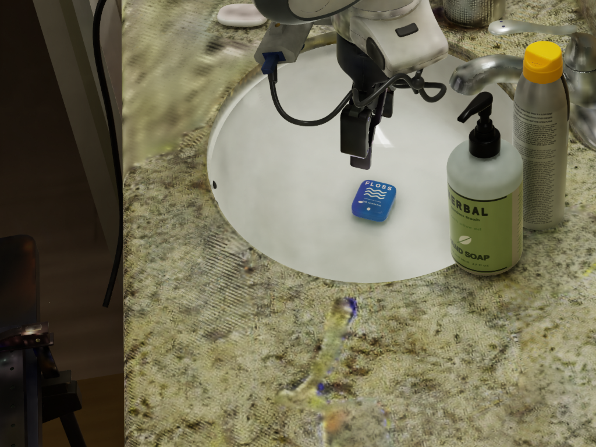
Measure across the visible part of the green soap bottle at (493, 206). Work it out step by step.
True size ≈ 6.7 cm
Edge pixels: (448, 208), (522, 206)
Size in pixels = √((522 - 448)² + (208 - 206)²) = 74 px
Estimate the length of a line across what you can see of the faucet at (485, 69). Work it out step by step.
True size ≈ 3.0 cm
Edge pixels: (482, 56), (490, 84)
Size in pixels = √((490 - 482)² + (84 - 56)²) = 29 px
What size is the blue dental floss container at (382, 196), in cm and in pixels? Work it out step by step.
True size ≈ 4.5 cm
Edge pixels: (355, 194), (392, 206)
Size in pixels = √((392 - 355)² + (206 - 194)²) = 39 px
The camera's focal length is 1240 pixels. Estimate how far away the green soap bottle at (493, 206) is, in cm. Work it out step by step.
Depth = focal length × true size / size in pixels = 1240 × 6.7 / 74 = 112.3 cm
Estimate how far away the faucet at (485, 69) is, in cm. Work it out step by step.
Depth = focal length × true size / size in pixels = 1240 × 3.0 / 29 = 128.3 cm
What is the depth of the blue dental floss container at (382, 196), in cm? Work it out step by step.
Depth = focal length × true size / size in pixels = 1240 × 4.5 / 39 = 143.1 cm
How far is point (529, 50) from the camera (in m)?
1.086
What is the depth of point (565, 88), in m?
1.101
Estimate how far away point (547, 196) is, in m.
1.168
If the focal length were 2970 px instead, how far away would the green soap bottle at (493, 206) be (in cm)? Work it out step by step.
Depth = focal length × true size / size in pixels = 2970 × 6.7 / 74 = 268.9 cm
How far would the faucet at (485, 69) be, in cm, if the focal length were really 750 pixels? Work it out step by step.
Depth = focal length × true size / size in pixels = 750 × 3.0 / 29 = 77.6 cm
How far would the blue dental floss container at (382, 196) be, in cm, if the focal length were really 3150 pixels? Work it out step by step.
Depth = focal length × true size / size in pixels = 3150 × 4.5 / 39 = 363.5 cm
